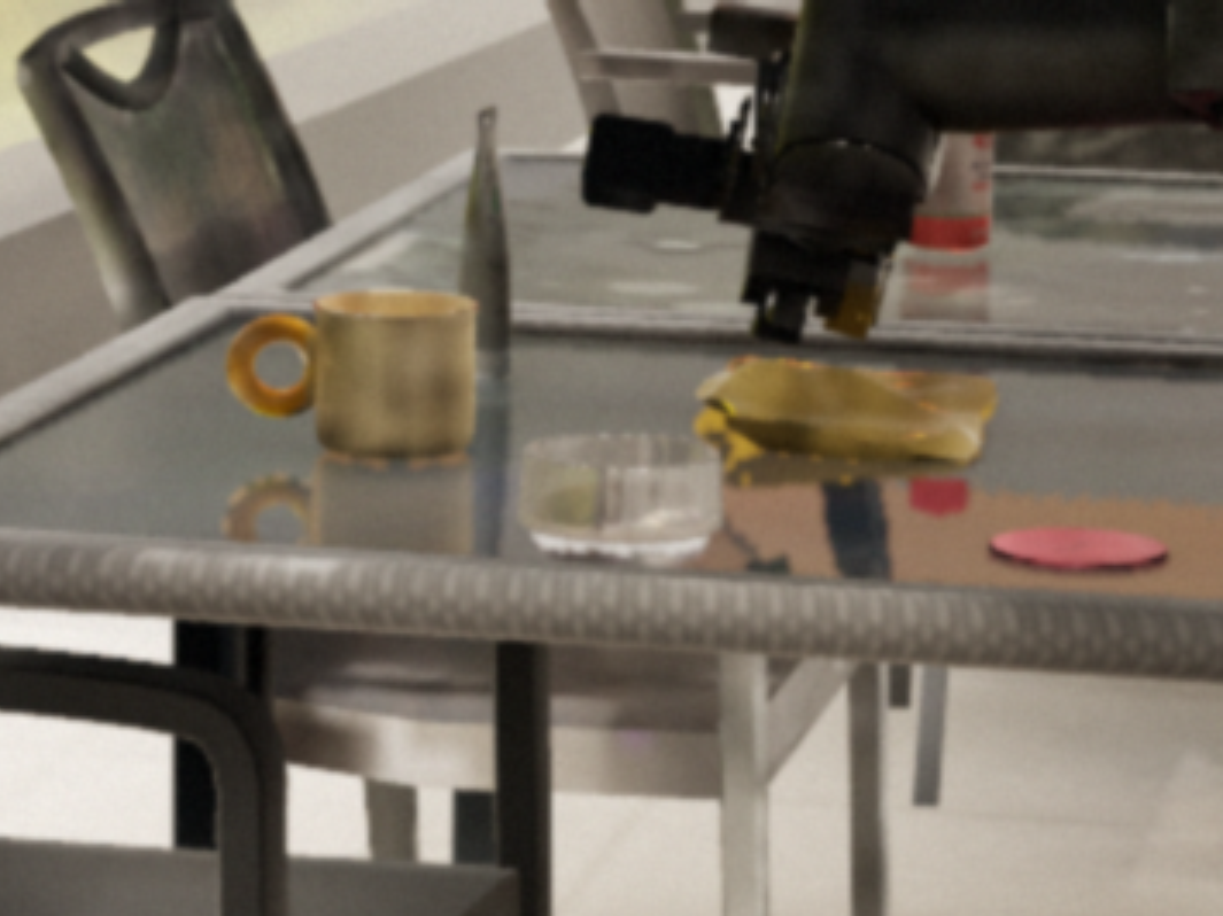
The crinkled gold sheet at (945, 432) from the small round dish at (611, 476), distance, in cm?
=> 34 cm.
How wide is the cream mug, in cm?
=> 14 cm.
Guess how far the crinkled gold sheet is from the lens. (in cm)
=> 301 cm.
